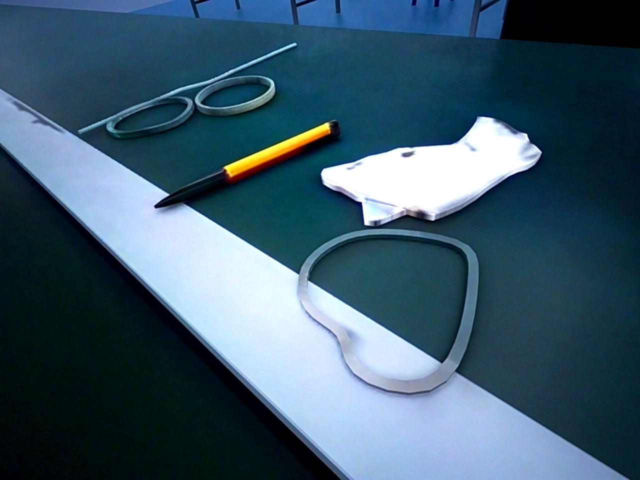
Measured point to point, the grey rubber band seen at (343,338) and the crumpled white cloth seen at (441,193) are 10.0 centimeters apart.
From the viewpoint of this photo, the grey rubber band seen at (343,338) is 12.9 centimeters away.
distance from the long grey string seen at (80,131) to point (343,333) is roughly 31.0 centimeters
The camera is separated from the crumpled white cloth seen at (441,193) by 18.1 centimeters.
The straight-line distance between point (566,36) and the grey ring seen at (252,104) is 36.9 centimeters.
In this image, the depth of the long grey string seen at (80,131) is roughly 29.8 centimeters.
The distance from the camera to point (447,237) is 16.0 centimeters.
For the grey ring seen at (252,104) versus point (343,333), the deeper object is the grey ring seen at (252,104).
